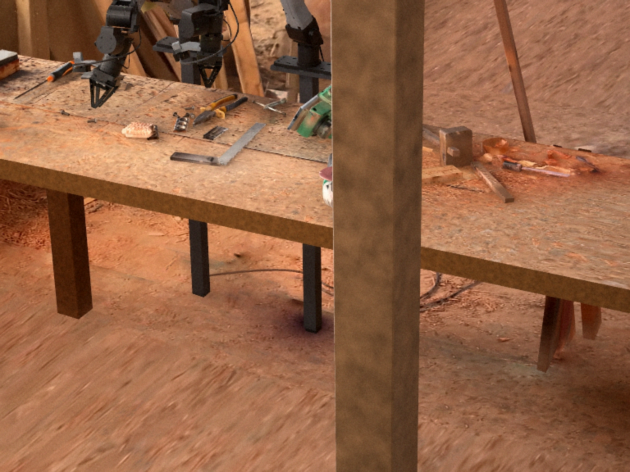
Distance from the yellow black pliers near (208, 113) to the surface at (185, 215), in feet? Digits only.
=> 1.6
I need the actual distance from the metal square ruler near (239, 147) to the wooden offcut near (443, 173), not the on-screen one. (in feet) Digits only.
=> 1.8
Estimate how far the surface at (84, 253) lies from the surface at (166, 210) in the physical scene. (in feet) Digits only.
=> 3.5
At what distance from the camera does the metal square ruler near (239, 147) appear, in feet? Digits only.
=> 14.2
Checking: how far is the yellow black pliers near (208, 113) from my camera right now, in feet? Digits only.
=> 14.8
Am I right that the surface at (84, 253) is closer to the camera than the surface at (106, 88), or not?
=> No
